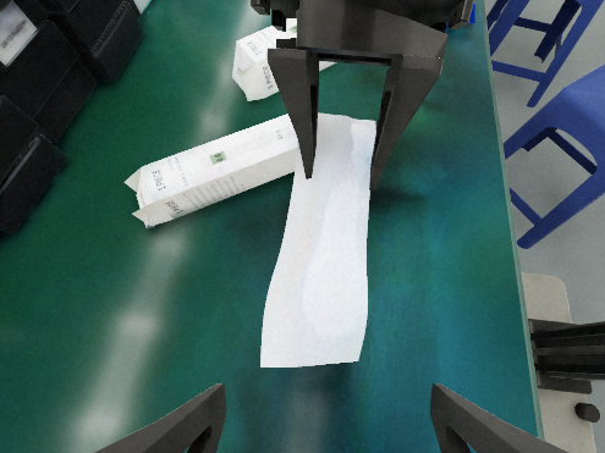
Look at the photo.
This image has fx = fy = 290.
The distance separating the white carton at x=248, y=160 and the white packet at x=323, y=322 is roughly 18.4 cm.
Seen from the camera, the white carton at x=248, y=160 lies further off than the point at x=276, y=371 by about 4.4 cm.
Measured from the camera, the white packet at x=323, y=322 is 14.5 cm away.
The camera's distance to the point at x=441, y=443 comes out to 9.4 cm.
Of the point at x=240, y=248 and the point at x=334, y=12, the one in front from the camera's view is the point at x=334, y=12.
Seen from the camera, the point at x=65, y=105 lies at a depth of 36.1 cm.
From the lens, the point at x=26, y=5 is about 31.0 cm away.
